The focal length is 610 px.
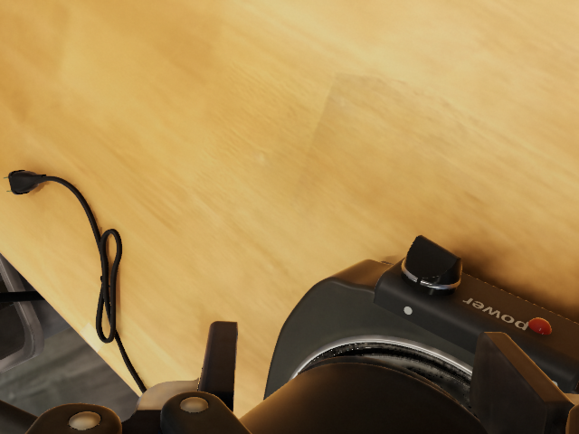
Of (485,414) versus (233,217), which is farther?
(233,217)

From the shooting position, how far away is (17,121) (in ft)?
1.851

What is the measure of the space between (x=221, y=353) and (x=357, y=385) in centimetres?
14.6

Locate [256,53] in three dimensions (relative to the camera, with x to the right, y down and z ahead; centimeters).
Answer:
(-2.1, -10.3, 38.5)

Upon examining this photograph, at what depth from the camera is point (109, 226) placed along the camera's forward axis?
0.522 m

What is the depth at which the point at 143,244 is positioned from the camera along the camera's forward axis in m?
0.502

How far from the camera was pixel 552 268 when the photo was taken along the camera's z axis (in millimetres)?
311

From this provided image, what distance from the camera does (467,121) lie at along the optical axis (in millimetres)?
318

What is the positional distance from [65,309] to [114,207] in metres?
0.151

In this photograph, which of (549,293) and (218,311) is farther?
(218,311)

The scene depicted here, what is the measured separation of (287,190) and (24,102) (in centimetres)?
29.3

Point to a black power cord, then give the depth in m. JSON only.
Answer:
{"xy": [23, 177], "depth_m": 0.554}

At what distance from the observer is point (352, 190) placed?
370 millimetres

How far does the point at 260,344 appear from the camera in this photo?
0.451 meters

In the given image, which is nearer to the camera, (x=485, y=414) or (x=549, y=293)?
(x=485, y=414)

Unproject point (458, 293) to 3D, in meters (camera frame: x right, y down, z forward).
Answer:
(0.081, 0.037, 0.294)

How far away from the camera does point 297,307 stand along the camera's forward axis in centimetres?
33.5

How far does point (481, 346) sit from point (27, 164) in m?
0.517
